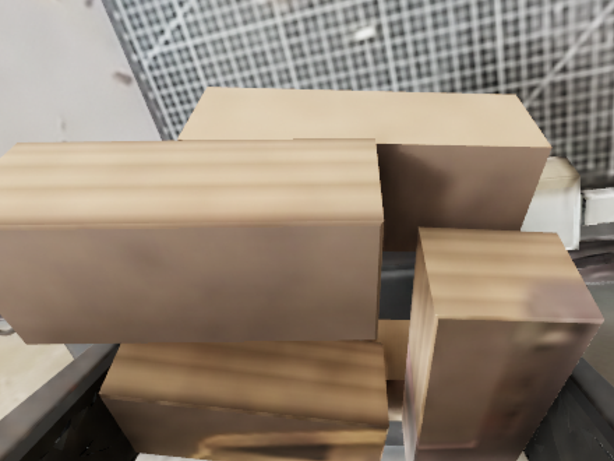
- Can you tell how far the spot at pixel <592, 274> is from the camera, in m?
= 0.227
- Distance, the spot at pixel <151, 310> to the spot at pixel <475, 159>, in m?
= 0.047
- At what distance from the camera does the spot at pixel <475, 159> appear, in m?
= 0.059
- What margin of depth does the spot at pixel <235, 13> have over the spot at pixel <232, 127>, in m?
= 0.154
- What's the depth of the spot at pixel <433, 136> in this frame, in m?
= 0.060
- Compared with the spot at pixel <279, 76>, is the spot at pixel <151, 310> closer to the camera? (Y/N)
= Y.
